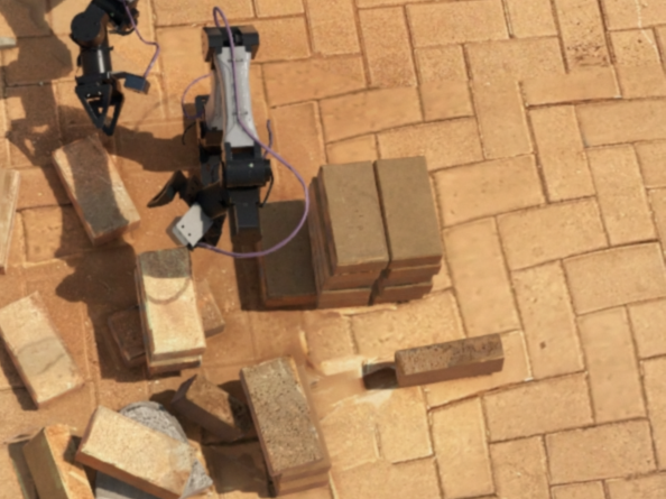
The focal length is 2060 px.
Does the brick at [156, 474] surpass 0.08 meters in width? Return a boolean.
True
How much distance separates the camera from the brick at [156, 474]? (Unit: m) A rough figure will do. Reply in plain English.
Somewhere near 3.7 meters.
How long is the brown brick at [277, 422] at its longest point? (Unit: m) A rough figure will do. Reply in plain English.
around 0.2 meters
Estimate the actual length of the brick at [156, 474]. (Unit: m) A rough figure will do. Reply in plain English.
I'd say 0.2 meters.
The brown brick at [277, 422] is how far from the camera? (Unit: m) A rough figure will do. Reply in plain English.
The brown brick at [277, 422] sits about 3.7 meters away.
